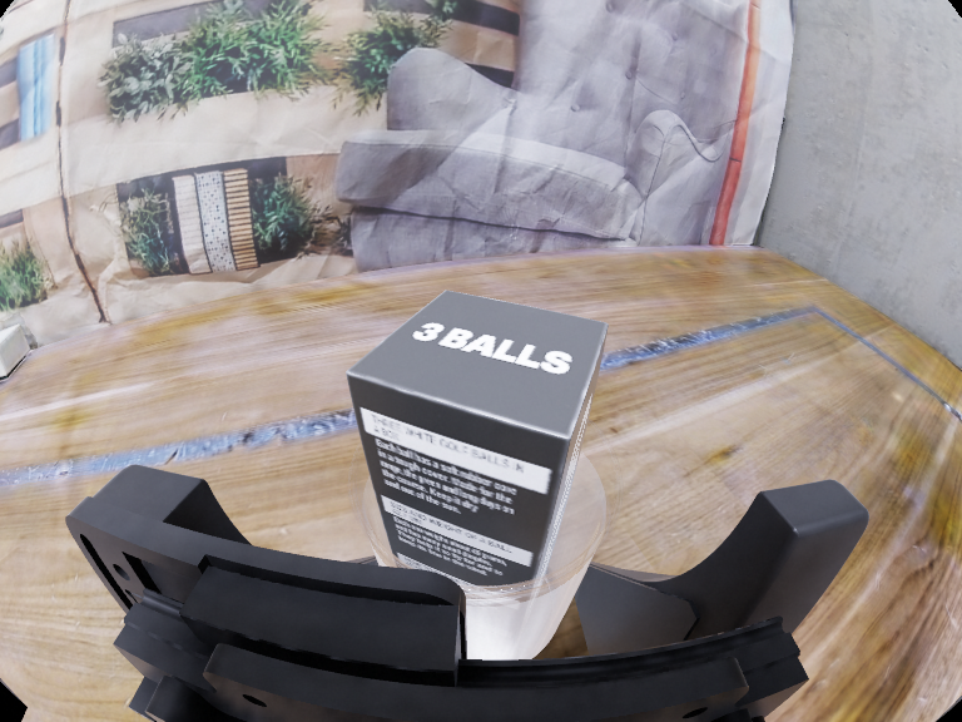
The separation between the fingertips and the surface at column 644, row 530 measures 9.5 cm.
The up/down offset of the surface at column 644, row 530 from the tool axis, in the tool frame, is 2.2 cm down.
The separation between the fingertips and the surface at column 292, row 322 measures 31.5 cm.
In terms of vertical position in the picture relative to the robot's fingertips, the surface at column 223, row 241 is further up.
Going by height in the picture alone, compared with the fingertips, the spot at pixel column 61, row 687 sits lower.
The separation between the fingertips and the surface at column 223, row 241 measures 43.0 cm.
